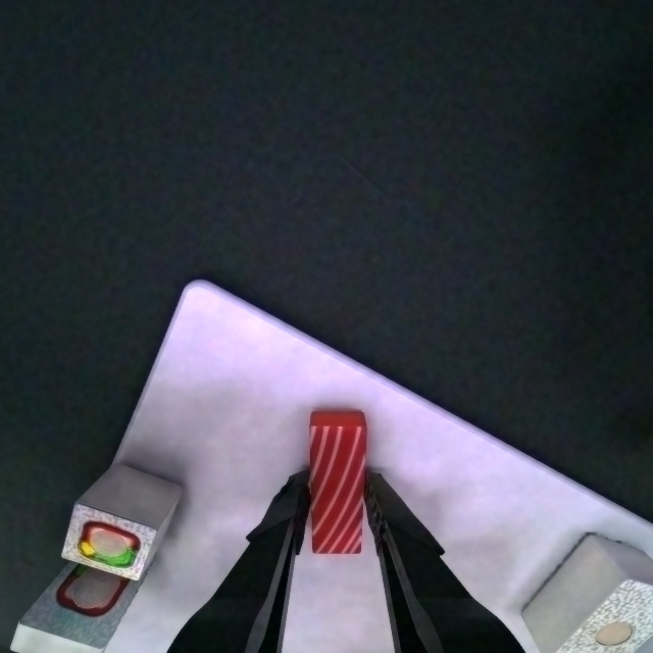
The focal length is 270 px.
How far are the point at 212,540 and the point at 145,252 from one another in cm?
15.4

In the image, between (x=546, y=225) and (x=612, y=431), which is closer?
(x=546, y=225)

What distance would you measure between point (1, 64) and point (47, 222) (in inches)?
2.06

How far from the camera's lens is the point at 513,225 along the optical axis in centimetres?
10.8

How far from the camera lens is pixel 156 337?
0.407ft

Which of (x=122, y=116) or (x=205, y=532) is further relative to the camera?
(x=205, y=532)

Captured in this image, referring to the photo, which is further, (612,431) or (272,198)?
(612,431)

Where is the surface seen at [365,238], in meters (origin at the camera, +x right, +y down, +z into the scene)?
(0.016, -0.036, 0.110)

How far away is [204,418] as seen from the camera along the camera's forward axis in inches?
5.04

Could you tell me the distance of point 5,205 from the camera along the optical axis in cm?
10.9

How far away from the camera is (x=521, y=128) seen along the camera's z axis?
9.8 centimetres

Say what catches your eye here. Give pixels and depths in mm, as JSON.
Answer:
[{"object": "salmon slice", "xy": [332, 502], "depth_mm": 125}, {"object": "white sushi slice", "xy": [132, 499], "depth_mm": 123}]

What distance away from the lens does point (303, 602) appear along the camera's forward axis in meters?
0.164

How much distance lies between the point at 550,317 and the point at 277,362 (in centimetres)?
12.1

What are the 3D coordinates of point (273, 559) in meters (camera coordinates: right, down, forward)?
(-0.017, 0.074, 0.086)

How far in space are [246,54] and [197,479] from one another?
181mm

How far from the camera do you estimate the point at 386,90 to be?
0.315 feet

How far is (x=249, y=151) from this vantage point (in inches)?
4.02
